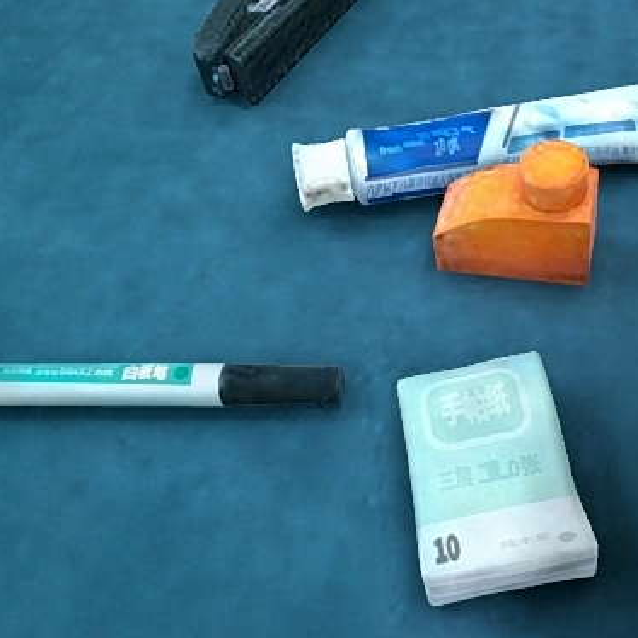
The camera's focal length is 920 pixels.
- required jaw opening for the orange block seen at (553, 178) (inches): 2.5
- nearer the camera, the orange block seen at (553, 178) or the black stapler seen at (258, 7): orange block
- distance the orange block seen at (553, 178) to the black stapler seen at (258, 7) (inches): 8.9
